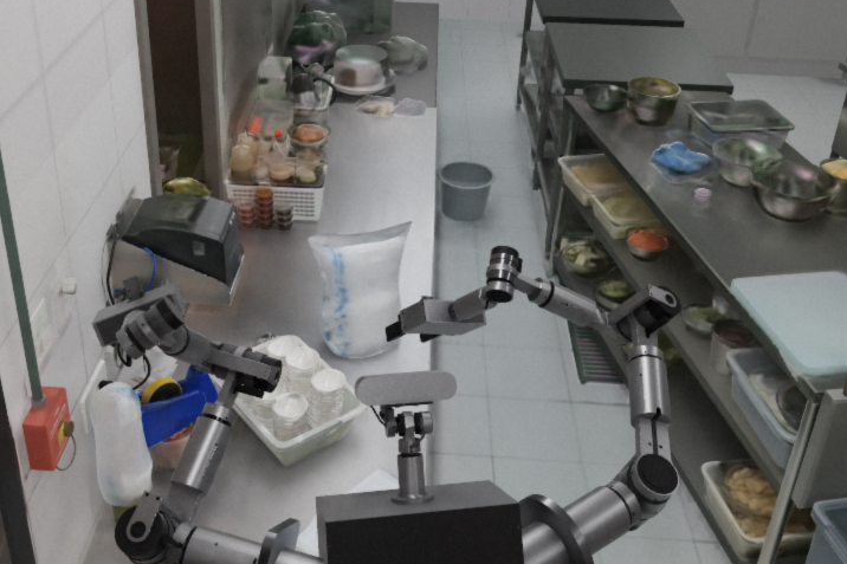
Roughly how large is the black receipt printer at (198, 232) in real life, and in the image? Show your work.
True size ≈ 22.2 cm
Endpoints: (139, 205), (239, 251)
Size in the image = sqrt((239 - 139)^2 + (251 - 205)^2) = 110 px
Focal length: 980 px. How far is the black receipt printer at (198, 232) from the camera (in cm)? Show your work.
Distance = focal length * true size / size in the image = 980 * 22.2 / 110 = 197.8 cm
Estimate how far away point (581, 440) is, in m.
3.338
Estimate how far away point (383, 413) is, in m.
1.496
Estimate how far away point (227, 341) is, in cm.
242.6
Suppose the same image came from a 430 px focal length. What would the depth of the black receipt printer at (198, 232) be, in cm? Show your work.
Distance = focal length * true size / size in the image = 430 * 22.2 / 110 = 86.8 cm
